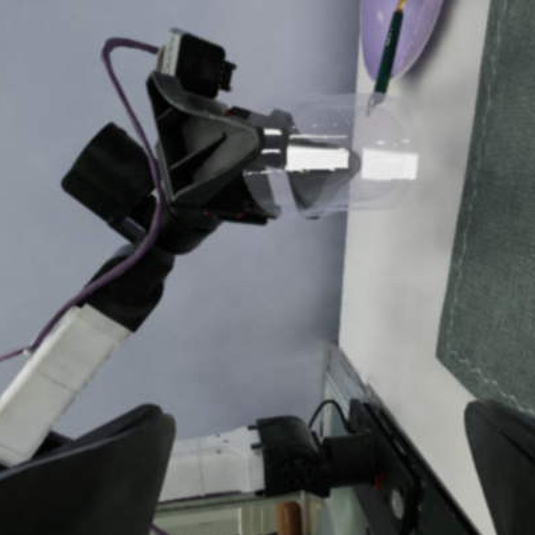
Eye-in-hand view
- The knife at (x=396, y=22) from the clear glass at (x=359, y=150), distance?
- 293mm
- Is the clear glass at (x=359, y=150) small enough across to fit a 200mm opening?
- Yes
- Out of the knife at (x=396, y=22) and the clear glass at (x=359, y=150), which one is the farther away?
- The knife
